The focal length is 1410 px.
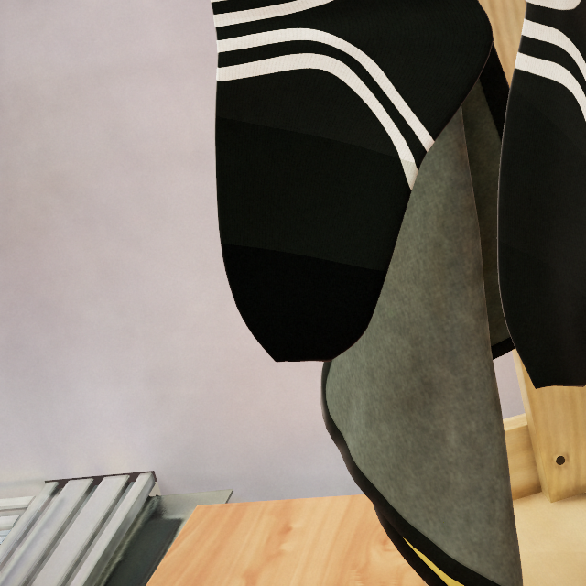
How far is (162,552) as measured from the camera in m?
0.97

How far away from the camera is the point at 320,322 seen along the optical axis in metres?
0.51

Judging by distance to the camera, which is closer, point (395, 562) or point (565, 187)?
point (565, 187)

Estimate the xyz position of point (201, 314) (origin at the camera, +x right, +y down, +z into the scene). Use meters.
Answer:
(-0.065, 0.015, 1.000)

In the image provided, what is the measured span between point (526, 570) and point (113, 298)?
0.36 meters

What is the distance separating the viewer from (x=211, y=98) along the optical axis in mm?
937

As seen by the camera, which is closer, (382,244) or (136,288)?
(382,244)

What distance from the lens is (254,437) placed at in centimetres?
102.9

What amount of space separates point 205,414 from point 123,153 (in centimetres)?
20.3

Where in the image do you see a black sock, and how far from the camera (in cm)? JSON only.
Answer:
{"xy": [324, 222], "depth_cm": 49.9}

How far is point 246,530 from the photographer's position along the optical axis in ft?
3.12

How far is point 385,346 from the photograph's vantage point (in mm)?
584

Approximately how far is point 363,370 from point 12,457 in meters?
0.55

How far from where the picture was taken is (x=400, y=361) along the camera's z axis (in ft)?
1.89

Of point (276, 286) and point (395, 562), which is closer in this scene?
point (276, 286)

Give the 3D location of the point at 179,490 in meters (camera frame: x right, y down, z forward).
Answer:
(-0.085, 0.149, 1.062)

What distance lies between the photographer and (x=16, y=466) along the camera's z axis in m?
1.09

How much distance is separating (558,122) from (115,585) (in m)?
0.59
